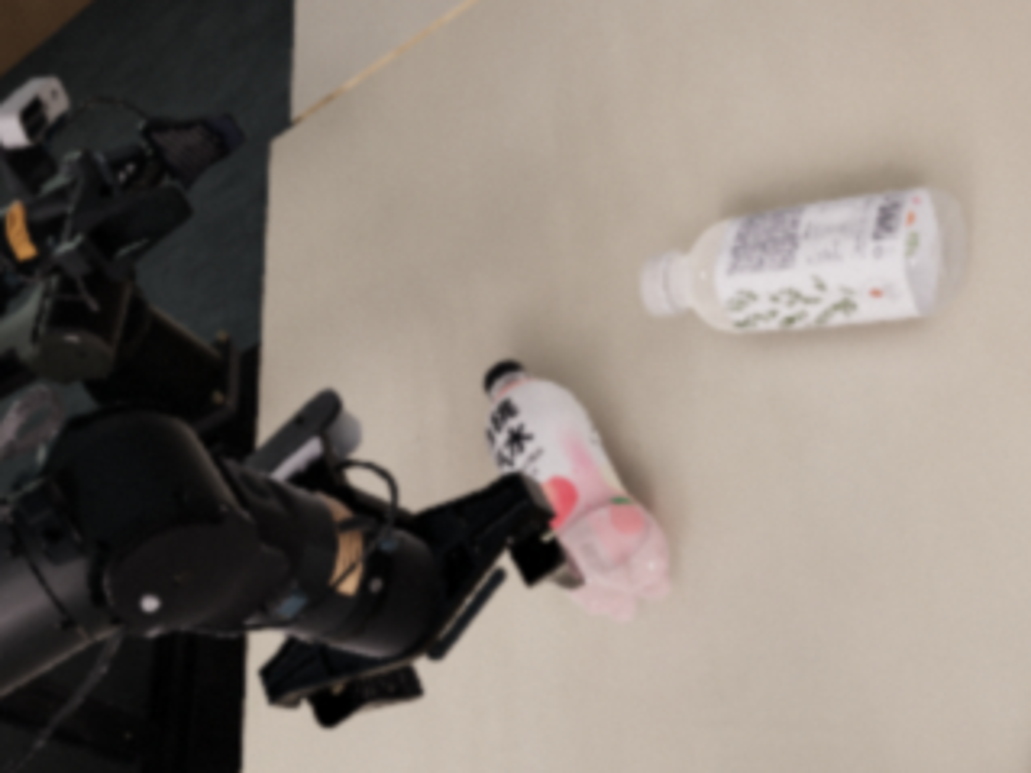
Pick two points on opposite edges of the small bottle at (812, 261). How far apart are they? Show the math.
Physical size ≈ 7.0 cm
Endpoints: (806, 203), (819, 326)
Size in pixels = √((819 − 806)² + (326 − 203)²) = 124 px
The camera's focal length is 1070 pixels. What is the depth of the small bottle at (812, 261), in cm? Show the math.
Depth = focal length × physical size ÷ size in pixels = 1070 × 7.0 ÷ 124 = 60.4 cm
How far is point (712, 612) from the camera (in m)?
0.609
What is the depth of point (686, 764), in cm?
57.9
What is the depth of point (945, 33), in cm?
68.8
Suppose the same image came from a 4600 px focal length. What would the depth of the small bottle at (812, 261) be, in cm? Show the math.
Depth = focal length × physical size ÷ size in pixels = 4600 × 7.0 ÷ 124 = 259.7 cm
